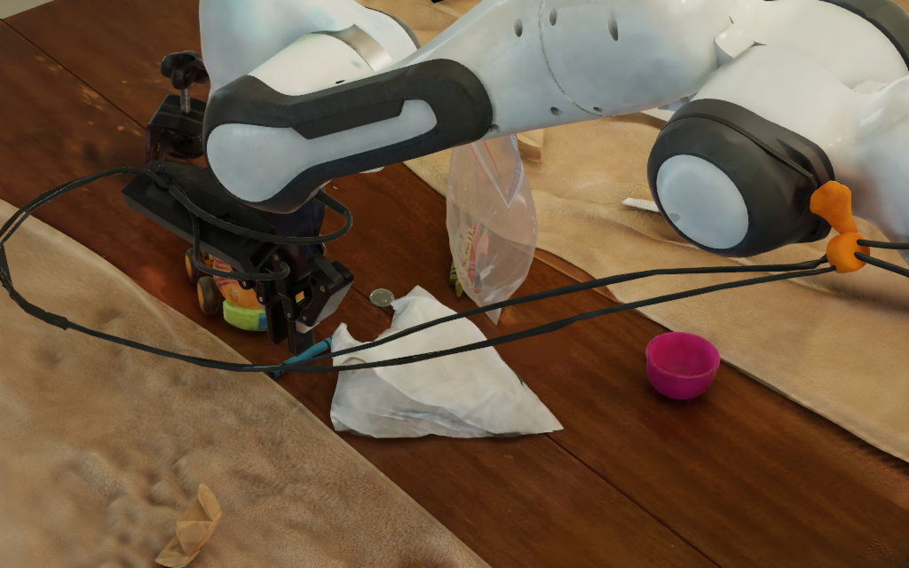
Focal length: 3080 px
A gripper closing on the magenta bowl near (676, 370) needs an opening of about 0.06 meters.
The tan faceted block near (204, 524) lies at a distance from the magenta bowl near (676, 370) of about 0.46 meters.
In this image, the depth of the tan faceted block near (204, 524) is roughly 2.23 meters.
